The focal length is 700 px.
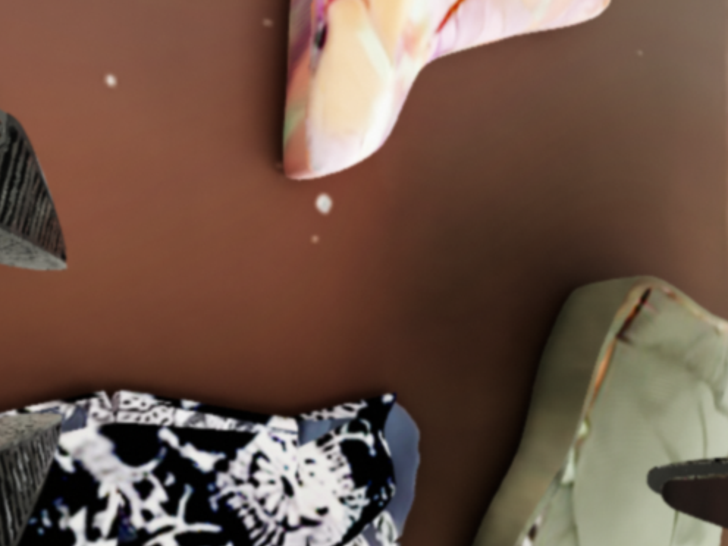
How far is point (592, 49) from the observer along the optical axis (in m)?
0.61

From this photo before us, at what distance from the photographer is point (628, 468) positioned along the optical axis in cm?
49.2

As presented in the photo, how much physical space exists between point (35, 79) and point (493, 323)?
346mm

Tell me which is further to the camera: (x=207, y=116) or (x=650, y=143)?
(x=650, y=143)

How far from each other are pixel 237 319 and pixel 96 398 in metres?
0.10

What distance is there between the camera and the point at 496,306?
534 mm

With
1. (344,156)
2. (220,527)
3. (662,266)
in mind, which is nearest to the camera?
(220,527)

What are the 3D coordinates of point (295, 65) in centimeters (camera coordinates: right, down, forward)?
(-4.2, -12.4, 42.7)

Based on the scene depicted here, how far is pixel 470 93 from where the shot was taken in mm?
536

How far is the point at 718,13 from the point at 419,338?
47.3cm

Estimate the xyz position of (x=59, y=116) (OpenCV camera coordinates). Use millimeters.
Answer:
(-164, -84, 372)

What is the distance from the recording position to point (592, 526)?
47.8 cm

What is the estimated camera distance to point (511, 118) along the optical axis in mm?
557

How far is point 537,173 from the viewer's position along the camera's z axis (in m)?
0.57

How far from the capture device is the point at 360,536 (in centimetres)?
42.6

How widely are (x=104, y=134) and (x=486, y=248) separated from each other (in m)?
0.28

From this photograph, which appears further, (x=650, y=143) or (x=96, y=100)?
(x=650, y=143)
